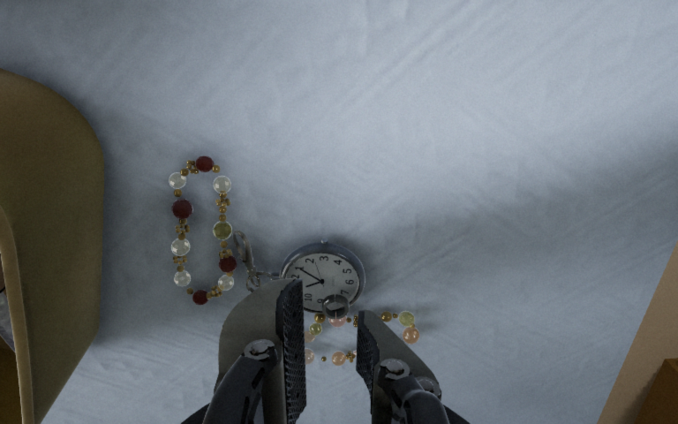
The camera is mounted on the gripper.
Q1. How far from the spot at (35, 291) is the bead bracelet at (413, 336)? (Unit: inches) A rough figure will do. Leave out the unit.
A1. 6

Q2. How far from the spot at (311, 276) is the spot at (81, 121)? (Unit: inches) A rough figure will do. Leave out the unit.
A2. 4

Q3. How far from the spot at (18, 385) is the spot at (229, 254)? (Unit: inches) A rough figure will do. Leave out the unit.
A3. 5

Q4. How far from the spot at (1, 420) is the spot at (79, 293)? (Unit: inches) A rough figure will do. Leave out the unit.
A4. 3

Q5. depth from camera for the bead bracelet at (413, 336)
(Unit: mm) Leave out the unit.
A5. 181

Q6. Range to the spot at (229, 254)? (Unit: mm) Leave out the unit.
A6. 160

